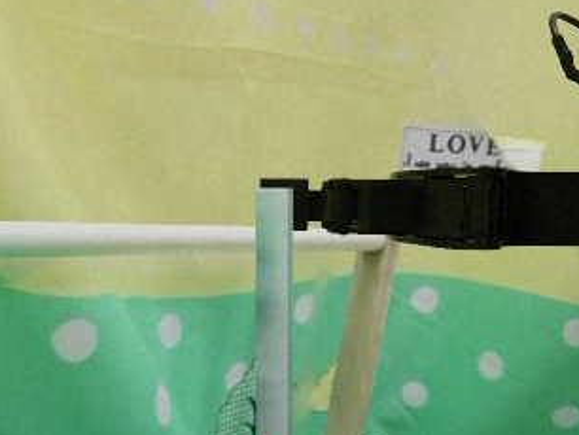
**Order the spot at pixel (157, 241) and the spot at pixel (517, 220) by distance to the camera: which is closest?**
The spot at pixel (517, 220) is nearer the lens.

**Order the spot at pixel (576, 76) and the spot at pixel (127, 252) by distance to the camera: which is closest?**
The spot at pixel (576, 76) is nearer the lens.

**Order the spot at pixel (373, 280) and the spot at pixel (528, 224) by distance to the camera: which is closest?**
The spot at pixel (528, 224) is nearer the lens.

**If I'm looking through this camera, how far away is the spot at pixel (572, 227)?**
About 23.2 cm from the camera.

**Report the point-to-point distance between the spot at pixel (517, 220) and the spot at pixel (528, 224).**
roughly 0.5 cm

